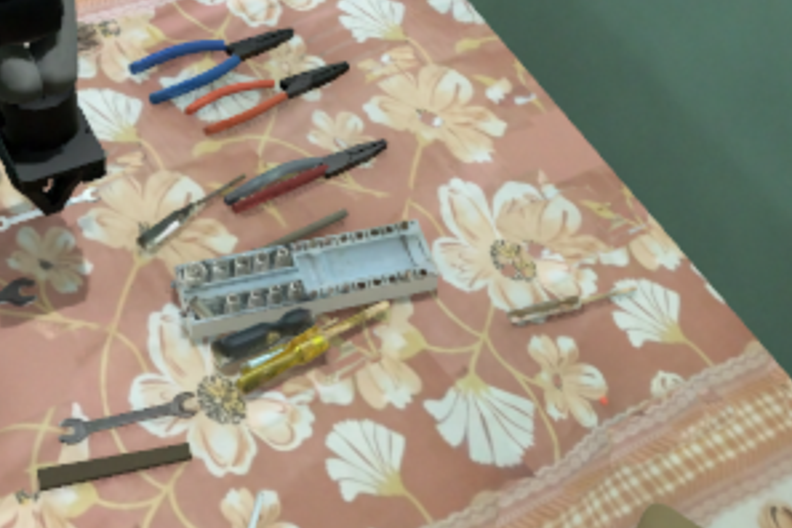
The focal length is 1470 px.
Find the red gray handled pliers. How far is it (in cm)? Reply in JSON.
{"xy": [353, 156], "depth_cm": 129.1}
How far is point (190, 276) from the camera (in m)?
1.175
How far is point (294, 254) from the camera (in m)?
1.200
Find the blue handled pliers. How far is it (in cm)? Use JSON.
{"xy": [236, 49], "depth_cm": 135.4}
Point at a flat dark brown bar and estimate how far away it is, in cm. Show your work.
Pixel: (145, 462)
Endpoints: (37, 479), (191, 453)
Apparent span = √((191 − 37)² + (479 − 453)²) = 156 px
Real span ≈ 11.1 cm
Depth = focal length × real span / apparent span = 1470 × 11.1 / 156 = 104.6 cm
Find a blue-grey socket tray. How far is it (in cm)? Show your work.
Pixel: (366, 260)
Endpoints: (181, 302), (431, 252)
Apparent span = √((431 − 181)² + (302 − 252)²) = 255 px
Real span ≈ 20.9 cm
Depth = focal length × real span / apparent span = 1470 × 20.9 / 255 = 120.5 cm
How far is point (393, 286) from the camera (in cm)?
119.8
